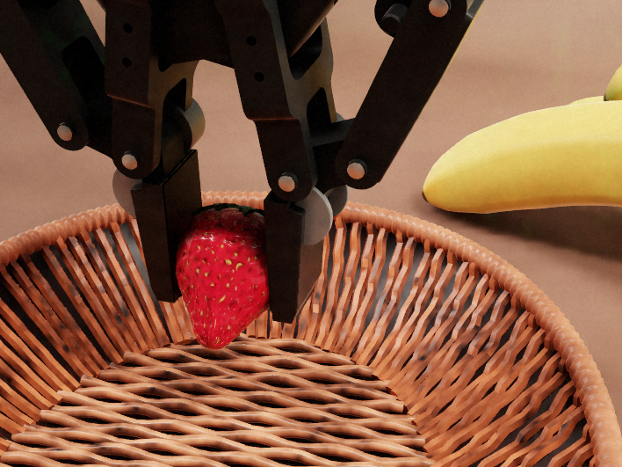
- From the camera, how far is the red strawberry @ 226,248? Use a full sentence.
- The camera is separated from the red strawberry @ 226,248 by 31.7 cm.
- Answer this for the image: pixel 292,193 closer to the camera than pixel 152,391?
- Yes.
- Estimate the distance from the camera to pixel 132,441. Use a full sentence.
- The range from the camera to pixel 132,441 is 33.8 cm.
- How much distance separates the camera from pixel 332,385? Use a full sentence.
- The depth at pixel 332,385 is 36.0 cm.
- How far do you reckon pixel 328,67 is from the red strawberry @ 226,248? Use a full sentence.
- A straight line from pixel 328,67 to the red strawberry @ 226,248 would be 5.5 cm long.
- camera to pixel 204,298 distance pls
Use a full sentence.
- From the lens, pixel 204,298 is about 31.8 cm away.
